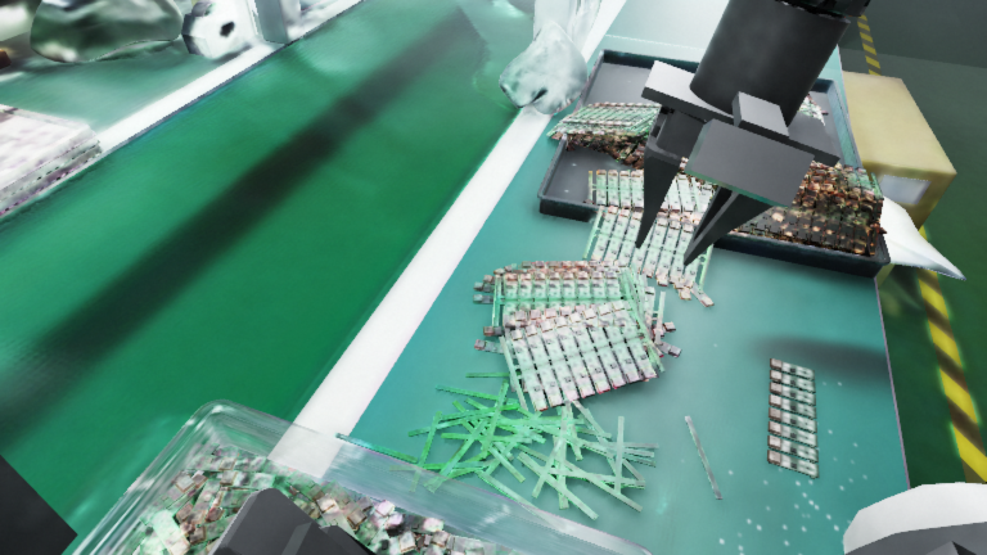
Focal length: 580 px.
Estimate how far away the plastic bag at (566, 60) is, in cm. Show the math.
Physical size ≈ 8.6 cm
Opposite edges: (536, 34), (588, 79)
Apparent size = √((588 - 536)² + (79 - 34)²) = 69 px
Distance from the camera = focal length × physical size / apparent size = 580 × 8.6 / 69 = 72.3 cm
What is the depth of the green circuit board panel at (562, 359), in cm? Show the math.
Physical size ≈ 10.9 cm
Opposite edges: (511, 375), (648, 333)
Apparent size = √((648 - 511)² + (375 - 333)²) = 143 px
Distance from the camera = focal length × physical size / apparent size = 580 × 10.9 / 143 = 44.2 cm
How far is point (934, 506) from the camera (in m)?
0.080
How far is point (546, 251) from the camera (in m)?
0.547
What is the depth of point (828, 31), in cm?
26.8
